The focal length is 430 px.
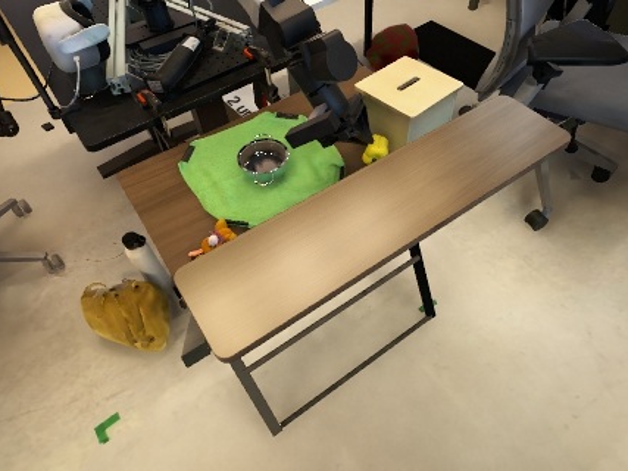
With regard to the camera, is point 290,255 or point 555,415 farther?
point 555,415

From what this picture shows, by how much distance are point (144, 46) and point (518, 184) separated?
1421 millimetres

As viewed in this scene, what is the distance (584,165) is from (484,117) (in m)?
1.33

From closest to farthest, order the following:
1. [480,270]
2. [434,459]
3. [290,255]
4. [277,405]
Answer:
[290,255] → [434,459] → [277,405] → [480,270]

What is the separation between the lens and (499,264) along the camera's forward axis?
1.49m

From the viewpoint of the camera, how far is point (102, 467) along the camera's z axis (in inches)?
47.03

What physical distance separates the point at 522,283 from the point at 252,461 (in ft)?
3.35

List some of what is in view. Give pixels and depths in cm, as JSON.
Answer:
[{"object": "silver pot", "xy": [253, 158], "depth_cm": 87.0}, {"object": "headset", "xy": [74, 33], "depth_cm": 85.7}]

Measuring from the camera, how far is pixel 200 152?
895 mm

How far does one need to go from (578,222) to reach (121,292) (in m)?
1.63

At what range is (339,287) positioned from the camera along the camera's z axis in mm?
531

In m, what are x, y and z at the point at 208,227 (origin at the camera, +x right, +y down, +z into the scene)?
(-0.189, -0.014, 0.771)

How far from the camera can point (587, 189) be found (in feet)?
5.46

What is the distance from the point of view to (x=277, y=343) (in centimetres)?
137.3

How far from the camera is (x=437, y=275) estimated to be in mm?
1479

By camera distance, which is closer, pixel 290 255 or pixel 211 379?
pixel 290 255

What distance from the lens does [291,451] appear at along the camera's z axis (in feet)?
3.87

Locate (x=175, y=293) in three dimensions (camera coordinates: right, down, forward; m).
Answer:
(-0.475, 0.200, 1.487)
